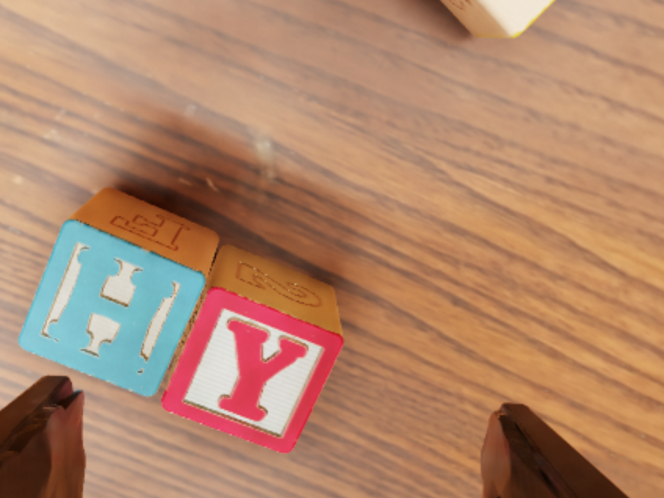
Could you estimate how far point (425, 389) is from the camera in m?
0.186

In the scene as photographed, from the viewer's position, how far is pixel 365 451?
0.624ft

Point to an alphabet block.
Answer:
[267, 313]

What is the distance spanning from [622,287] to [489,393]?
0.140 feet

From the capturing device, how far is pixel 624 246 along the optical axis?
17.8 centimetres

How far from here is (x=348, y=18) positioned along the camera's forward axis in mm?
157

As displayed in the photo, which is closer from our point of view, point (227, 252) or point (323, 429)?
point (227, 252)

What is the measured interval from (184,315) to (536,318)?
0.090 m

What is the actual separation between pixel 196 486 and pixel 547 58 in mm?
139

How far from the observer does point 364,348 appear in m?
0.182

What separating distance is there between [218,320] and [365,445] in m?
0.067

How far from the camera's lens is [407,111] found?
165mm

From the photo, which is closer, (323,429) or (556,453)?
(556,453)

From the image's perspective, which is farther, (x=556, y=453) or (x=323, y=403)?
(x=323, y=403)

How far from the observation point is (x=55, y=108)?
15.9 cm

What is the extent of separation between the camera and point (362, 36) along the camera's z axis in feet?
0.521

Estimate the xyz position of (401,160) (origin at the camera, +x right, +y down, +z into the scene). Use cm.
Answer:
(1.6, -2.1, 16.8)

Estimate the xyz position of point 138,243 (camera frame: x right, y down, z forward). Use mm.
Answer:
(-38, -1, 140)

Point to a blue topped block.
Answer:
[141,268]
